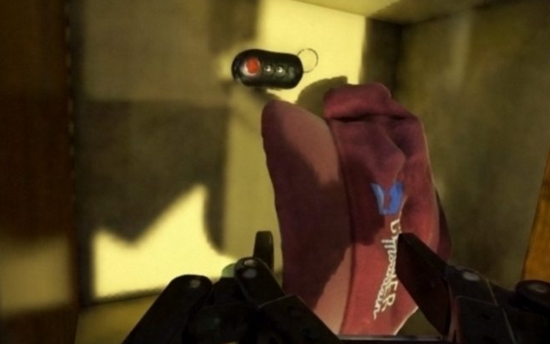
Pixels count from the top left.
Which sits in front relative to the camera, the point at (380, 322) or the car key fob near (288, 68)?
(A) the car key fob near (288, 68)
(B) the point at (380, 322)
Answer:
B
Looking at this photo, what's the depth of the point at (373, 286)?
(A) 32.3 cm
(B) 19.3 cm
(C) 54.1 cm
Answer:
B
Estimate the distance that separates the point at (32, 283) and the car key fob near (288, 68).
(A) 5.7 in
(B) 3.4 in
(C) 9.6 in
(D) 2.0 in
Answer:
C
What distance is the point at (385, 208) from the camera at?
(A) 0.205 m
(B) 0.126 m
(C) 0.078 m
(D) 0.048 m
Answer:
A
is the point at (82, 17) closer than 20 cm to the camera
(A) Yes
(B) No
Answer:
B
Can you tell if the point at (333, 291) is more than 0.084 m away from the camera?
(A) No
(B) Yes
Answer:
B
